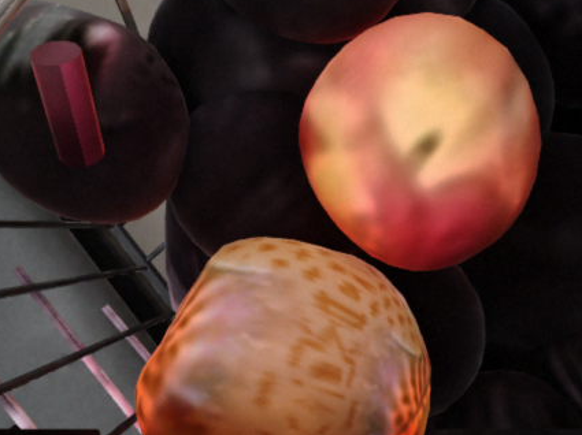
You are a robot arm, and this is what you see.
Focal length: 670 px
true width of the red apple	2.7 in
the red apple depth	7.2 in
